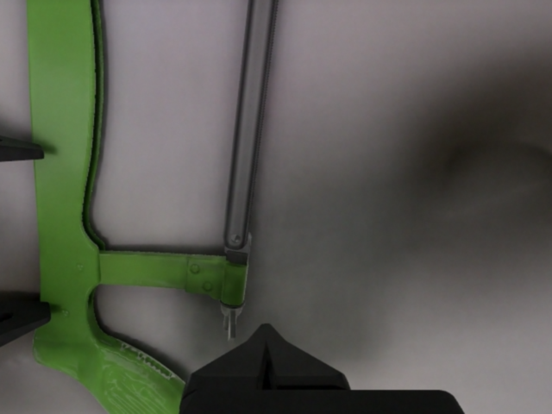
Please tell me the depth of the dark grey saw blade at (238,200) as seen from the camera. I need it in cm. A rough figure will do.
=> ~17 centimeters
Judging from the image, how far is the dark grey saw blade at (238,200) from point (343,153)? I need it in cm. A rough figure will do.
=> ~5 centimeters
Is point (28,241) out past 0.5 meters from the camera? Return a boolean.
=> false
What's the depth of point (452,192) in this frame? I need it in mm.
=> ~195 millimeters
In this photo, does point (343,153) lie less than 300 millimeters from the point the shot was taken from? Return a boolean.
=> true
